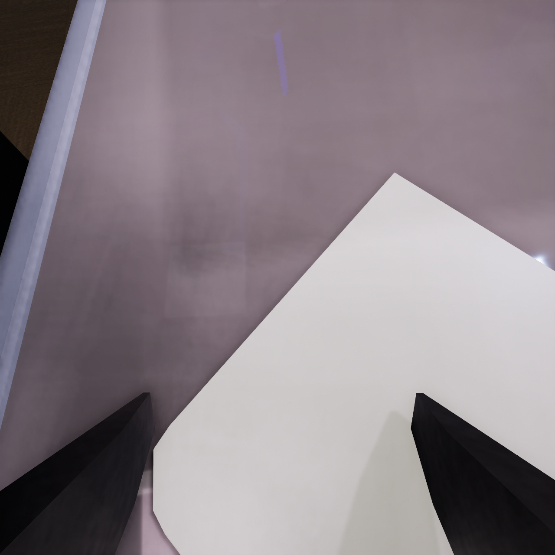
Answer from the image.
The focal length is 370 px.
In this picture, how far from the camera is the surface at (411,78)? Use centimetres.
13.7
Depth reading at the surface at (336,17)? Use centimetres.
15.4
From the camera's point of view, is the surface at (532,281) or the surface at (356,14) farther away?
surface at (356,14)
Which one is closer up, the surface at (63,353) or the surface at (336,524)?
surface at (336,524)
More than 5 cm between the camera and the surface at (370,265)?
yep
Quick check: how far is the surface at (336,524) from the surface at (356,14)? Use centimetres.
18.2
